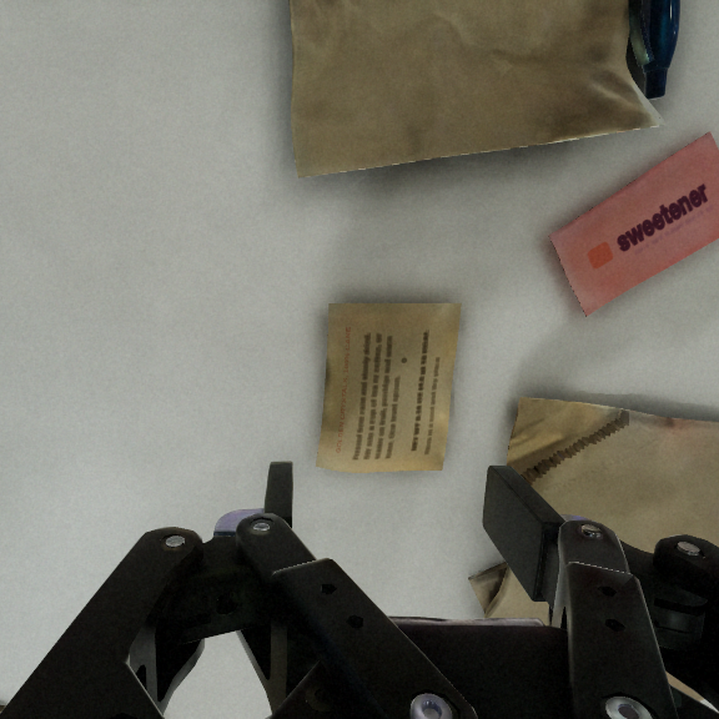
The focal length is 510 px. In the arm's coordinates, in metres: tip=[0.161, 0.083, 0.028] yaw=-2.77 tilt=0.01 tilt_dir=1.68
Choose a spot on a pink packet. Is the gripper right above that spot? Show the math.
Pink packet: at (708, 190)
Spot straight below the gripper: (374, 457)
Gap right in the picture ≈ 0.107 m
Gap up in the picture ≈ 0.097 m
Picture right, in the arm's axes = (cos(yaw), sin(yaw)) = (cos(-2.77), sin(-2.77)) = (-0.932, -0.363)
Picture up, in the arm's axes = (-sin(yaw), cos(yaw)) = (0.363, -0.932)
Move = gap right × picture right + gap up × picture up = 0.107 × (-0.932, -0.363) + 0.097 × (0.363, -0.932) = (-0.065, -0.129) m
Goal = tip + move = (0.161, 0.083) + (-0.065, -0.129) = (0.096, -0.046) m
Distance to move = √((-0.065)² + (-0.129)²) = 0.144 m
Lined up (within 0.02 m)? 0.144 ≥ 0.02, so no
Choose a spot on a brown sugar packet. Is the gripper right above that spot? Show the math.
Brown sugar packet: at (371, 425)
Spot straight below the gripper: (374, 457)
Gap right in the picture ≈ -0.003 m
Gap up in the picture ≈ 0.013 m
Picture right, in the arm's axes = (cos(yaw), sin(yaw)) = (cos(-2.77), sin(-2.77)) = (-0.932, -0.363)
Picture up, in the arm's axes = (-sin(yaw), cos(yaw)) = (0.363, -0.932)
Move = gap right × picture right + gap up × picture up = -0.003 × (-0.932, -0.363) + 0.013 × (0.363, -0.932) = (0.008, -0.011) m
Goal = tip + move = (0.161, 0.083) + (0.008, -0.011) = (0.169, 0.072) m
Distance to move = √(0.008² + (-0.011)²) = 0.014 m
Lined up (within 0.02 m)? 0.014 < 0.02, so yes
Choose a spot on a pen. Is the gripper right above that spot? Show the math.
Pen: at (649, 33)
Spot straight below the gripper: (374, 457)
Gap right in the picture ≈ 0.076 m
Gap up in the picture ≈ 0.141 m
Picture right, in the arm's axes = (cos(yaw), sin(yaw)) = (cos(-2.77), sin(-2.77)) = (-0.932, -0.363)
Picture up, in the arm's axes = (-sin(yaw), cos(yaw)) = (0.363, -0.932)
Move = gap right × picture right + gap up × picture up = 0.076 × (-0.932, -0.363) + 0.141 × (0.363, -0.932) = (-0.020, -0.159) m
Goal = tip + move = (0.161, 0.083) + (-0.020, -0.159) = (0.141, -0.076) m
Distance to move = √((-0.020)² + (-0.159)²) = 0.160 m
Lined up (within 0.02 m)? 0.160 ≥ 0.02, so no
